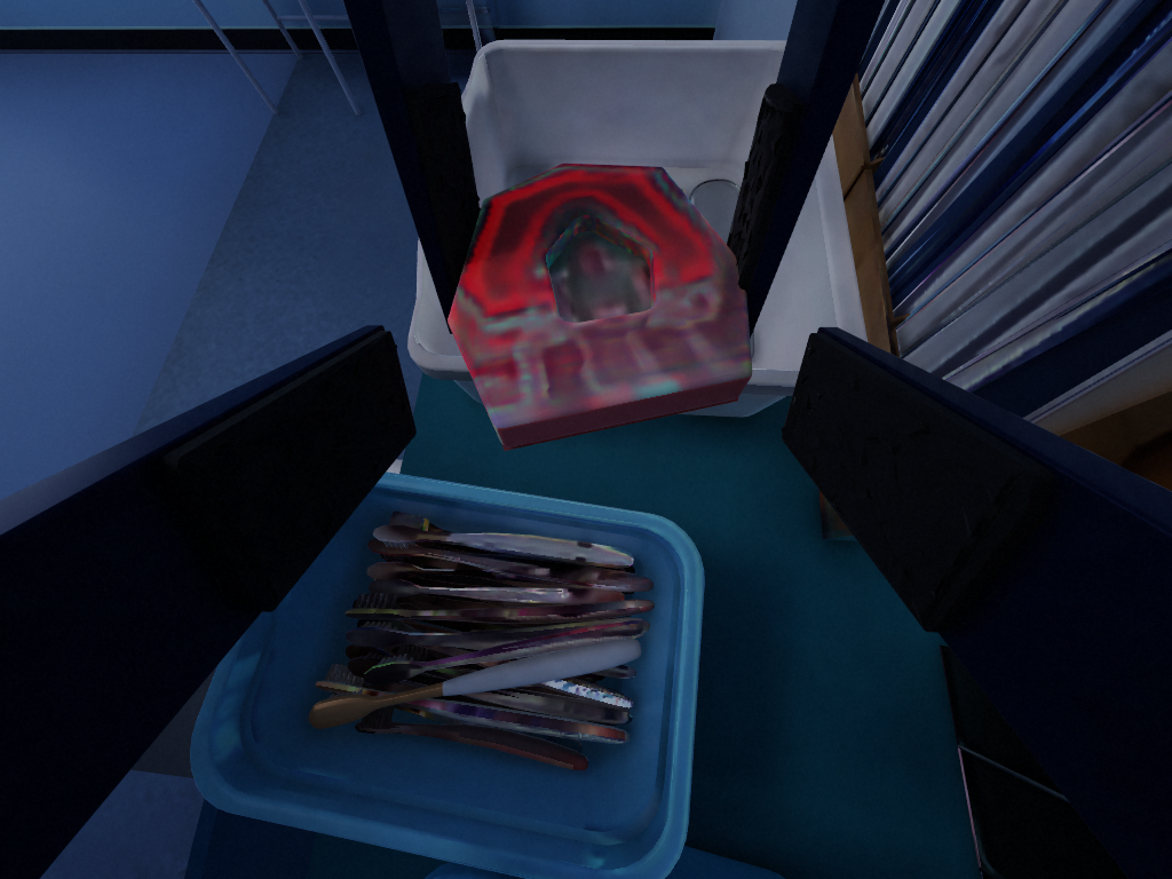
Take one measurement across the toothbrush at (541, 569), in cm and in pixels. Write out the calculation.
Real size ~ 18.5 cm
Endpoints: (367, 546), (653, 585)
Apparent size = sqrt((653 - 367)**2 + (585 - 546)**2) = 289 px
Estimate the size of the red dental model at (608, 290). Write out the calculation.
Real size ~ 7.1 cm
Endpoints: (448, 325), (737, 263)
Apparent size = sqrt((737 - 448)**2 + (325 - 263)**2) = 296 px
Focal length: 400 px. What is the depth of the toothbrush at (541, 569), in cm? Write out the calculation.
Depth = focal length * real size / apparent size = 400 * 18.5 / 289 = 25.6 cm
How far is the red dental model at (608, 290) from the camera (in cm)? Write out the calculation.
Depth = focal length * real size / apparent size = 400 * 7.1 / 296 = 9.6 cm
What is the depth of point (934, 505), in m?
0.05
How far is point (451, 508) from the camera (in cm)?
23.7
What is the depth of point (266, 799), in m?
0.18
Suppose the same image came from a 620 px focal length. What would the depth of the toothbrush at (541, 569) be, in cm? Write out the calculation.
Depth = focal length * real size / apparent size = 620 * 18.5 / 289 = 39.7 cm
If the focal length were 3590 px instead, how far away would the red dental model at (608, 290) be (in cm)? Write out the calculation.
Depth = focal length * real size / apparent size = 3590 * 7.1 / 296 = 86.1 cm
